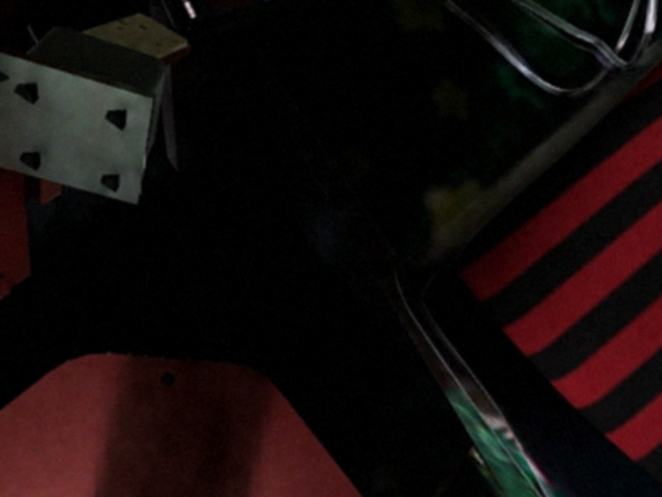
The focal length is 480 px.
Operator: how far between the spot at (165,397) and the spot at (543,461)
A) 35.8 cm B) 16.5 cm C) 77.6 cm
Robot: A) 35.8 cm
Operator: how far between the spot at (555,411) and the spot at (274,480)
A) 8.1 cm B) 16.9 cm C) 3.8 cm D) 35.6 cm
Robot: D) 35.6 cm
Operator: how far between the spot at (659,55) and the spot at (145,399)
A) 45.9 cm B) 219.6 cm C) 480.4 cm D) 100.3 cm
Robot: A) 45.9 cm
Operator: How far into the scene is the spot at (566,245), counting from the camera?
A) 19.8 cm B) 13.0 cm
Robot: A) 19.8 cm
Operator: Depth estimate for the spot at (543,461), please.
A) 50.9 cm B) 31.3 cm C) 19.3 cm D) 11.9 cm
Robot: C) 19.3 cm
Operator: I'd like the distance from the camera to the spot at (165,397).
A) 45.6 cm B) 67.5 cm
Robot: A) 45.6 cm
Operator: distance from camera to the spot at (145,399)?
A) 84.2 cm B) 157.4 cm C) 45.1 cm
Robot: C) 45.1 cm
